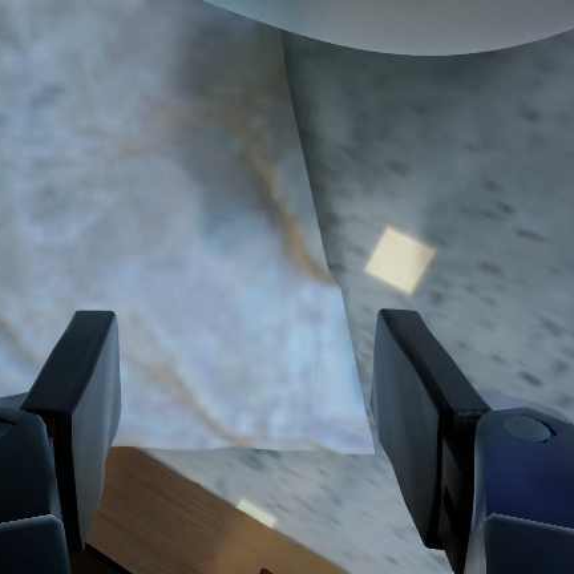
Projected onto the approach axis, the distance from the fingertips to pixel (80, 253) comes to 4.7 cm.
The distance between the camera and pixel (311, 314) comes out to 15.6 cm.
To be in line with pixel (80, 253), the fingertips should slide 3.9 cm left.
